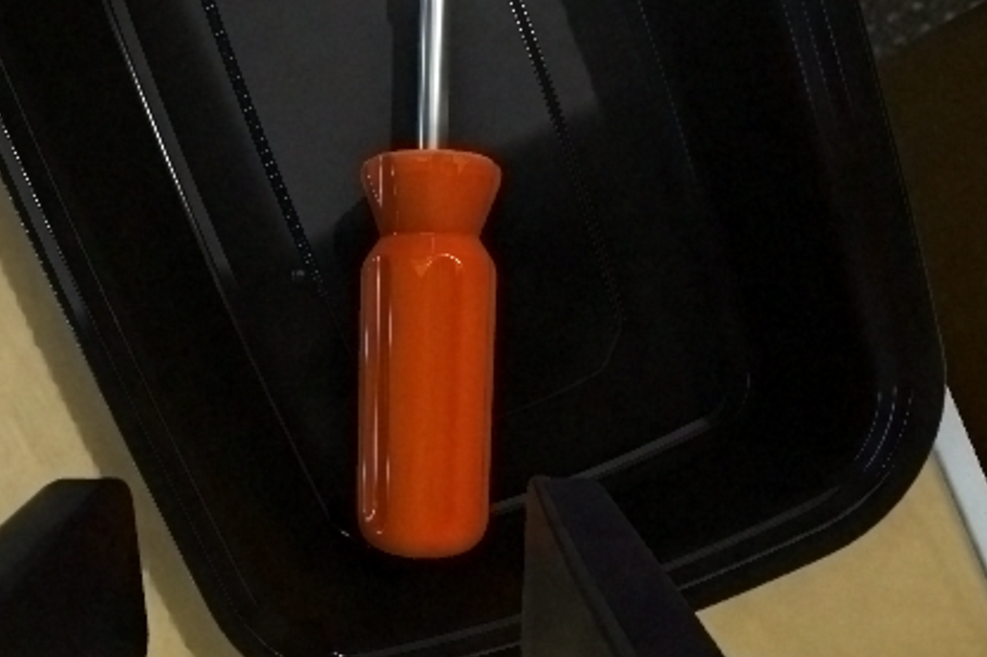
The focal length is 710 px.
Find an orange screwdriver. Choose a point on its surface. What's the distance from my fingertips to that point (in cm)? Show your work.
Where the fingertips would meet: at (335, 558), depth ≈ 7.3 cm
Orange screwdriver: at (432, 245), depth ≈ 14.5 cm
Ahead = object depth - fingertip depth = 14.5 - 7.3 = 7.2 cm
Right of the fingertips ≈ 1.3 cm
Down from the fingertips ≈ -4.8 cm
Straight-line distance = √(ahead² + right² + down²) = √(7.2² + 1.3² + (-4.8)²) = 8.8 cm
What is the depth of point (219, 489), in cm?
15.2
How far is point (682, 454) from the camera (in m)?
0.17
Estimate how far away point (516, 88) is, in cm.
16.3
